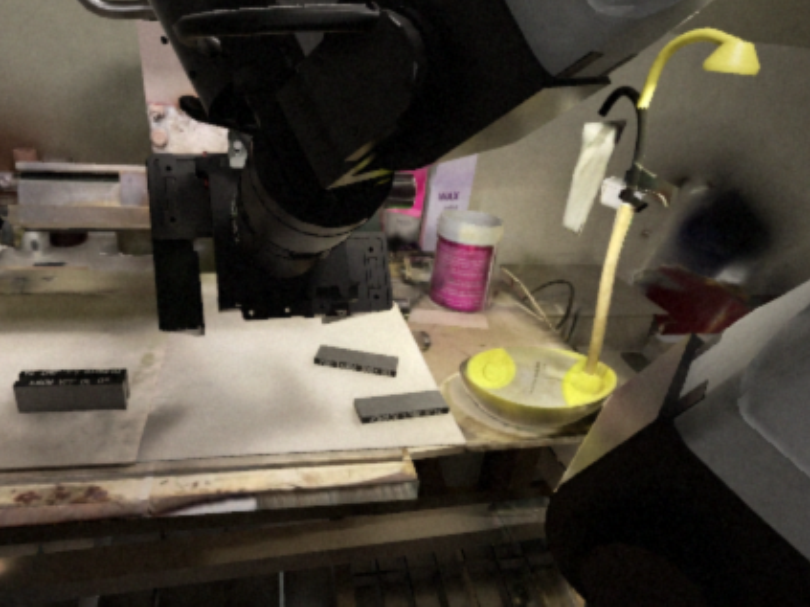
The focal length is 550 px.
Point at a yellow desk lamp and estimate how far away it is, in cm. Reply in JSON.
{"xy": [544, 401], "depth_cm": 60.3}
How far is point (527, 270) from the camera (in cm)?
113.8
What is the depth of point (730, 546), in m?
0.146
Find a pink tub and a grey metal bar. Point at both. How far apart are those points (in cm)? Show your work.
Pink tub: at (468, 234), depth ≈ 79.1 cm
Grey metal bar: at (391, 412), depth ≈ 40.8 cm
Difference across the image ≈ 22.0 cm
Depth difference = 79.1 - 40.8 = 38.3 cm
Total distance = sqrt(difference across the image^2 + depth difference^2) = sqrt(22.0^2 + 38.3^2) = 44.2 cm
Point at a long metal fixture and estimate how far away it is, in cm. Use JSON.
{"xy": [54, 192], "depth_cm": 41.1}
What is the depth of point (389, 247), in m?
1.046
